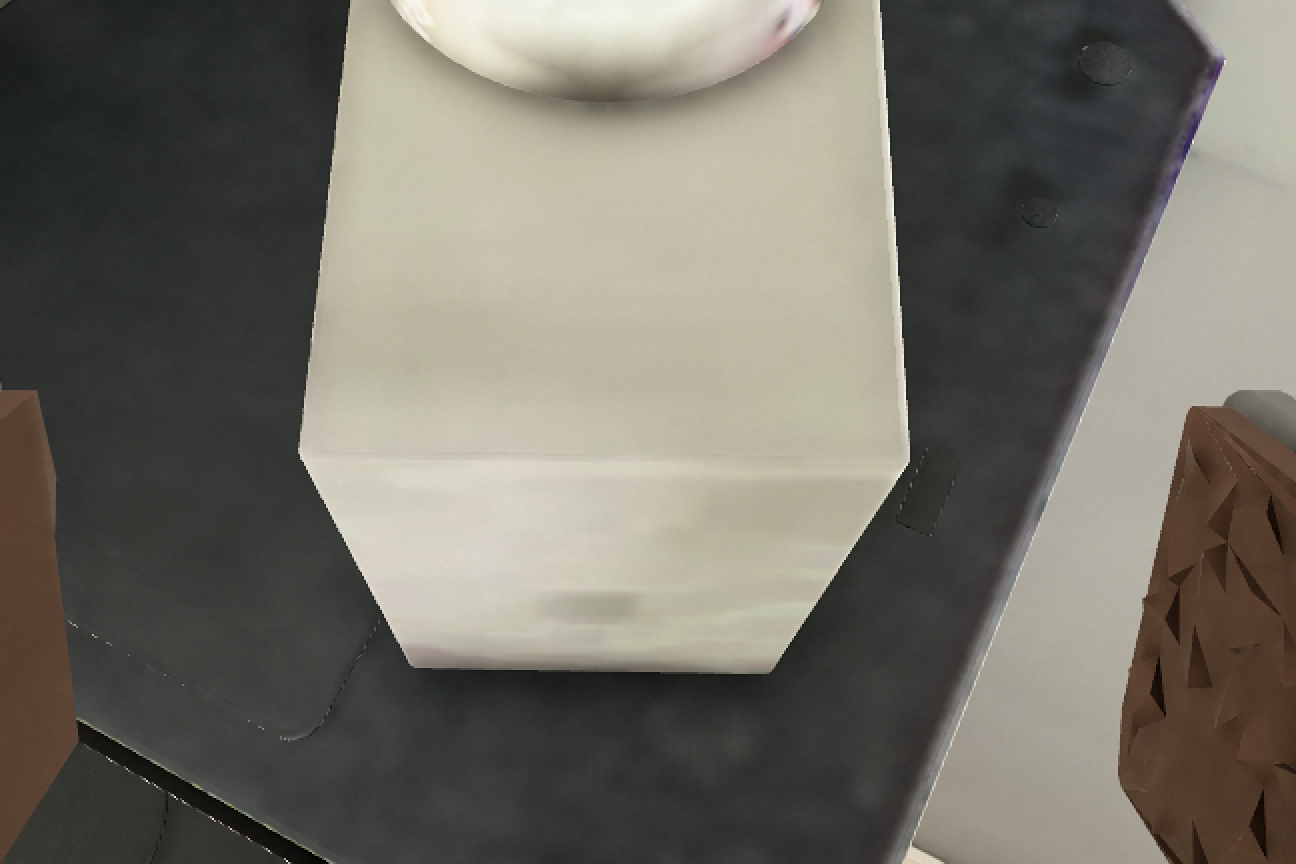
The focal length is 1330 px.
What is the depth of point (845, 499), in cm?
10.7
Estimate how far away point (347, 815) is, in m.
0.17
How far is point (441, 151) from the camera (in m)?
0.11
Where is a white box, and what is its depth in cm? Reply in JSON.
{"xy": [651, 373], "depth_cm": 10.4}
